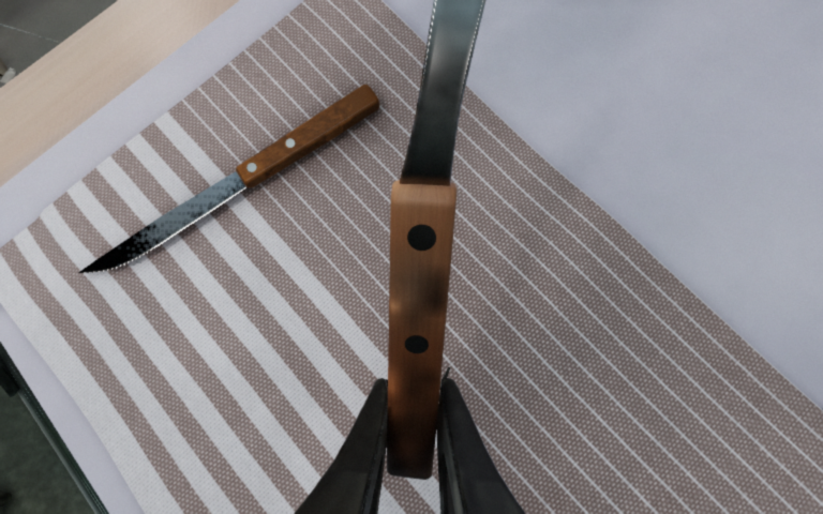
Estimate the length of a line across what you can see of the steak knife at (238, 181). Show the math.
Real size ≈ 19.6 cm
Endpoints: (98, 271), (375, 94)
Apparent size = √((375 - 98)² + (271 - 94)²) = 329 px
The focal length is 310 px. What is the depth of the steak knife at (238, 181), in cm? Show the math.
Distance = focal length · real size / apparent size = 310 · 19.6 / 329 = 18.5 cm
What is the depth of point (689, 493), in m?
0.159
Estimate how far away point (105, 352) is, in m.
0.180
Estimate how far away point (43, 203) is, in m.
0.199
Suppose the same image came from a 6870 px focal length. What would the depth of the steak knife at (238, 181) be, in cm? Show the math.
Distance = focal length · real size / apparent size = 6870 · 19.6 / 329 = 409.3 cm
